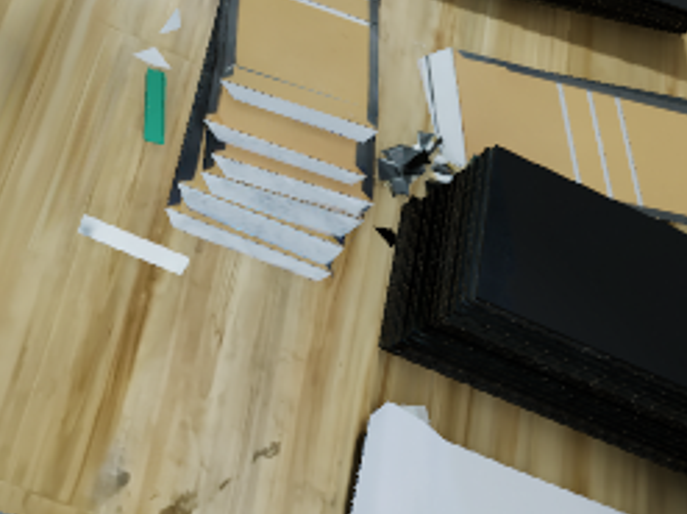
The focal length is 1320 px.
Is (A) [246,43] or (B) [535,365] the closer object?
(B) [535,365]

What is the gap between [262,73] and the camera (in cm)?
173.3

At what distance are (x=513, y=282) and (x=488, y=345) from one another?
117 millimetres

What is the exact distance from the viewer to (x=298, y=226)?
165.2 centimetres

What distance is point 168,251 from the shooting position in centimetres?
154.7

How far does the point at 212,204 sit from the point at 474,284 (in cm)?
34.0

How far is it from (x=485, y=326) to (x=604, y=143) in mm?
592

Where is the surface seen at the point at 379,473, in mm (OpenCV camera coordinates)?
(41, 245, 1499)

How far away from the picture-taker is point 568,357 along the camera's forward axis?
1.53 metres

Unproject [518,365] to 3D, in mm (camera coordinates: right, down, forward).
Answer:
(210, 131, 1609)

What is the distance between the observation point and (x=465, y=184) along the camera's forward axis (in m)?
1.61

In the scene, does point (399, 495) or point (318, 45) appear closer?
point (399, 495)

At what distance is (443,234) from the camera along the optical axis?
1652mm

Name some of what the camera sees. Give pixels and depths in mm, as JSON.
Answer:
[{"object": "tan cardboard panel", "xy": [285, 134], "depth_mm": 1703}]

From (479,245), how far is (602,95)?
616 millimetres

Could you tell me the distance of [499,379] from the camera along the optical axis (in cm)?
161.8

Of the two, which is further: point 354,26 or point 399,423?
point 354,26

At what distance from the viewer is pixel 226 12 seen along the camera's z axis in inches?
69.32
